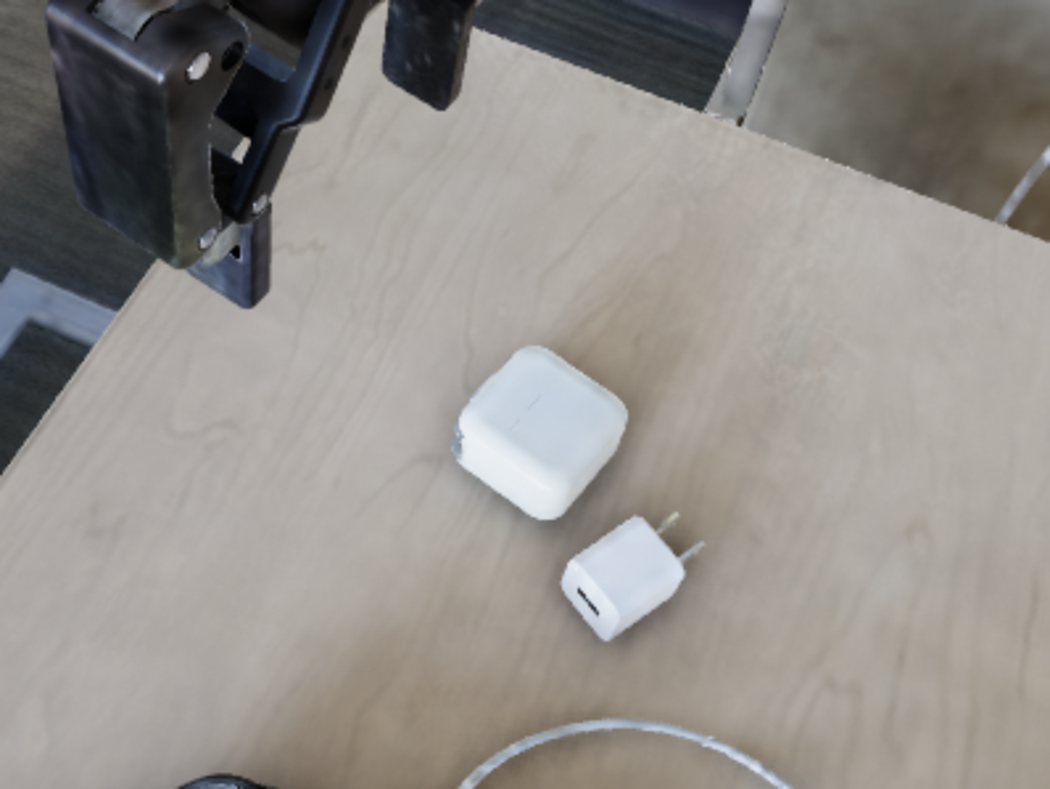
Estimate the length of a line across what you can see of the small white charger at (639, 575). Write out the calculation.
Real size ≈ 2.9 cm
Endpoints: (609, 533), (660, 604)
Size in the image = √((660 - 609)² + (604 - 533)²) = 87 px
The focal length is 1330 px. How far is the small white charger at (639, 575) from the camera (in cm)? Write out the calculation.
Depth = focal length × real size / size in the image = 1330 × 2.9 / 87 = 44.3 cm
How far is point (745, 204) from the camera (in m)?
0.527
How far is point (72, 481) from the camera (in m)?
0.452
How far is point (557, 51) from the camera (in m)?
1.595
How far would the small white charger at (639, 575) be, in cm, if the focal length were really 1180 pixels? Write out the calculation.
Depth = focal length × real size / size in the image = 1180 × 2.9 / 87 = 39.3 cm
